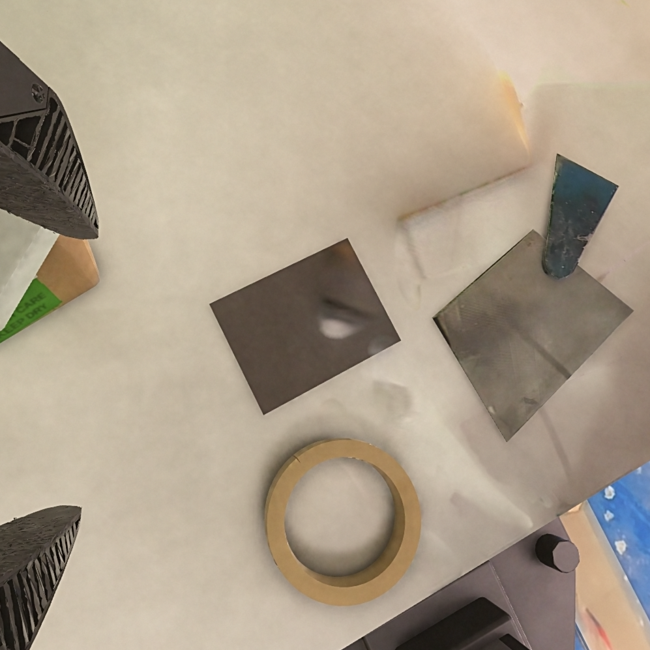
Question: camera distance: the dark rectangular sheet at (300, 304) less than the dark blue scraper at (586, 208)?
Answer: Yes.

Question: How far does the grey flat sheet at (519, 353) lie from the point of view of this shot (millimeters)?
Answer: Around 366 millimeters.

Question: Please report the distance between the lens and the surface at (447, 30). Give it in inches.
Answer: Around 16.0 inches.

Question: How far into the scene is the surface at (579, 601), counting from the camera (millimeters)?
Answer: Around 1170 millimeters.

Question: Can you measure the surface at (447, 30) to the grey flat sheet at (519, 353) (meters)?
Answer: Around 0.264 meters.

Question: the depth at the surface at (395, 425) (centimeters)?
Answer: Around 34.0 centimeters.

